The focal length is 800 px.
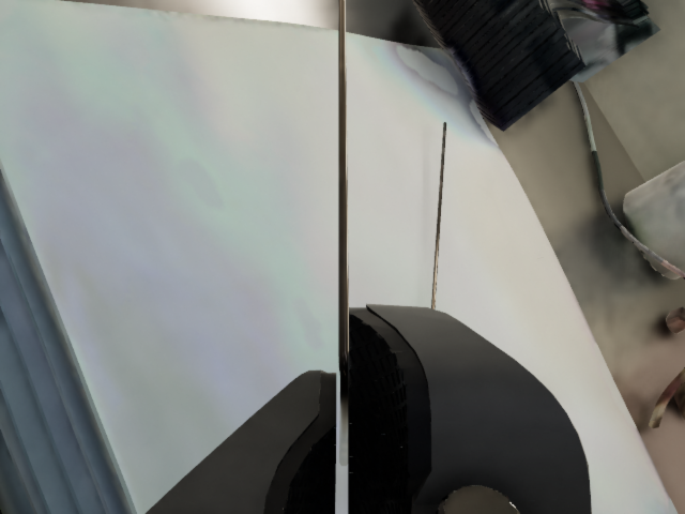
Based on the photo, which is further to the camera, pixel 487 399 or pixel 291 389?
pixel 291 389

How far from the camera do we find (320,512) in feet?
0.376

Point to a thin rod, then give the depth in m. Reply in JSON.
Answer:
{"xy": [345, 273], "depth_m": 0.134}

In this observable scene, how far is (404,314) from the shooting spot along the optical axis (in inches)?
3.99

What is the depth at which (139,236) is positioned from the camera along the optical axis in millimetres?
261

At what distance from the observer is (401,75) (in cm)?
43.3

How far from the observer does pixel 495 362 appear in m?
0.092

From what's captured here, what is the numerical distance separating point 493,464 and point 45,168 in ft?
0.655

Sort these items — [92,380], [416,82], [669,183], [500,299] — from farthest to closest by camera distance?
1. [669,183]
2. [416,82]
3. [500,299]
4. [92,380]

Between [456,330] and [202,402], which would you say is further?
[202,402]

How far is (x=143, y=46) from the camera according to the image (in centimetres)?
30.4

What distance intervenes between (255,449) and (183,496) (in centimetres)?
1.1

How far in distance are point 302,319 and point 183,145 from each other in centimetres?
7.8

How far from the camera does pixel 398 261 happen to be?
1.163 ft

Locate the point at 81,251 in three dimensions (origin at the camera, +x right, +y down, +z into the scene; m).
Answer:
(-0.079, -0.002, 0.243)

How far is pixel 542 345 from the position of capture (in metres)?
0.413

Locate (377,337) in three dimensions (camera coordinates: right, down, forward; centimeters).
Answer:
(0.4, 1.0, 9.7)

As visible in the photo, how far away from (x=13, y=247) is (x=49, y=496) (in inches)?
2.80
